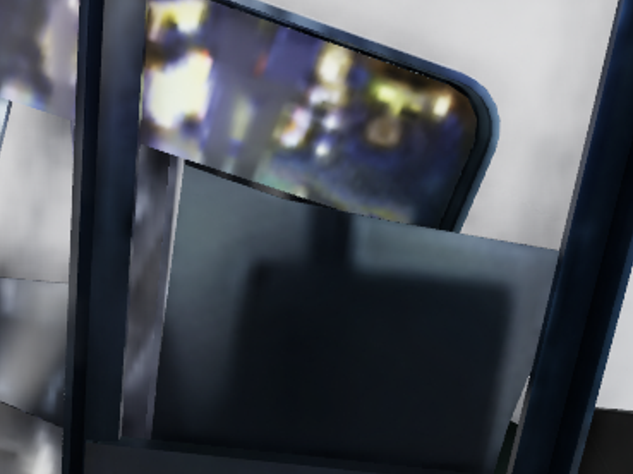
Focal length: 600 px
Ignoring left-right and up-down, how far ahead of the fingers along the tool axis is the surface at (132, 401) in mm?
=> 12 millimetres
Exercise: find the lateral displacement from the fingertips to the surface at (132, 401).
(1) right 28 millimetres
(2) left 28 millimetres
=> 2
